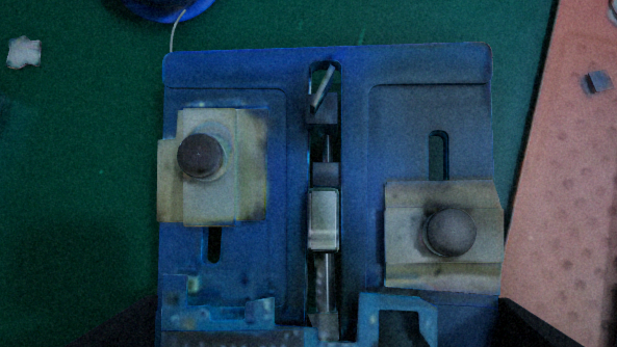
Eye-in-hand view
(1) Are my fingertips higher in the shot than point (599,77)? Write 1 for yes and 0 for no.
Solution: 0.
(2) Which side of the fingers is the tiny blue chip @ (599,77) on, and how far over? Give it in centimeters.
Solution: 8.7 cm to the right.
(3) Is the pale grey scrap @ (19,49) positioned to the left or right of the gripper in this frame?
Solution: Left, I think.
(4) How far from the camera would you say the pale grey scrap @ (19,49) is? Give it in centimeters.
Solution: 13.6 cm or so.
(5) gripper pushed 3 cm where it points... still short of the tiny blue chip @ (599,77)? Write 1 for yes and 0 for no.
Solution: 1
